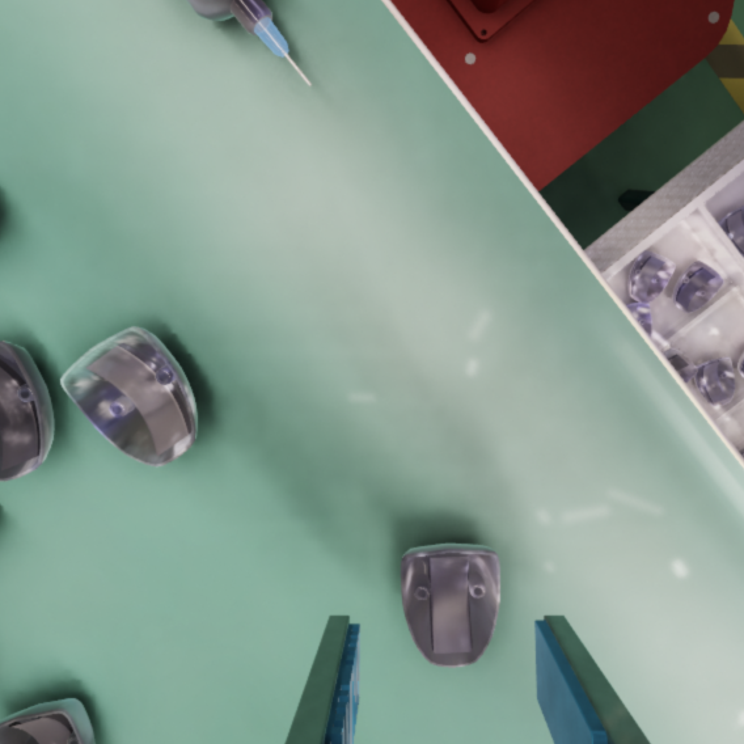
| width (the dark plastic shell near (435, 596)) | 3 cm |
| 3D distance between the translucent purple shell near (700, 283) and the dark plastic shell near (435, 596) | 40 cm |
| nearest to cam (the translucent purple shell near (700, 283)|the dark plastic shell near (435, 596)) | the dark plastic shell |
